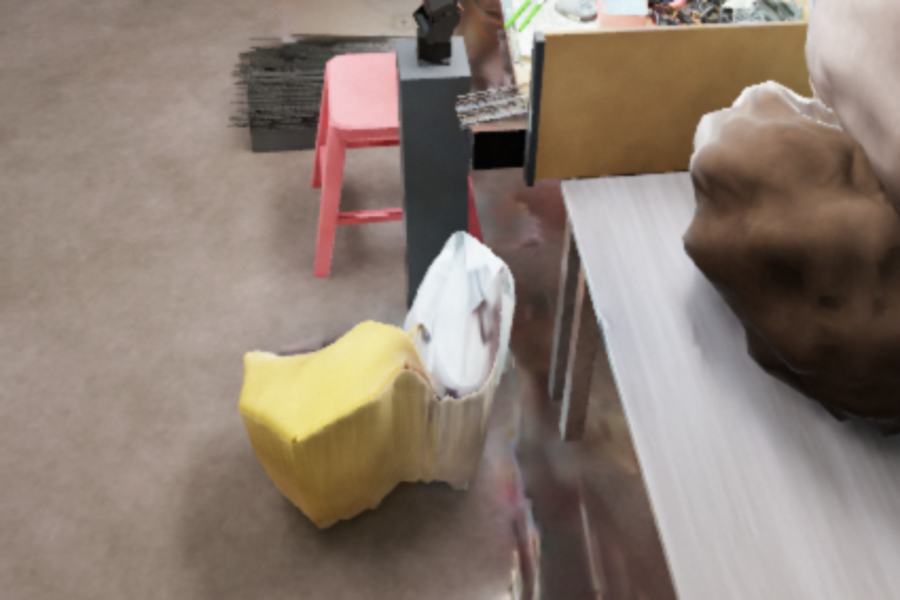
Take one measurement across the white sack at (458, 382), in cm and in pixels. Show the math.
Actual size: about 55.6 cm
Edges: (458, 231), (458, 489)
Size in pixels = 489 - 231 = 258 px
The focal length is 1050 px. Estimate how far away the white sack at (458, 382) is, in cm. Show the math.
Distance = focal length * actual size / size in pixels = 1050 * 55.6 / 258 = 226.3 cm
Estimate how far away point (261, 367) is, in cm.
205.1
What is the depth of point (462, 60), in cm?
212.1
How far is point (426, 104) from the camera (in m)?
2.115
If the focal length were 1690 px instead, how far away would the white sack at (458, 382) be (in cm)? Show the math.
Distance = focal length * actual size / size in pixels = 1690 * 55.6 / 258 = 364.2 cm
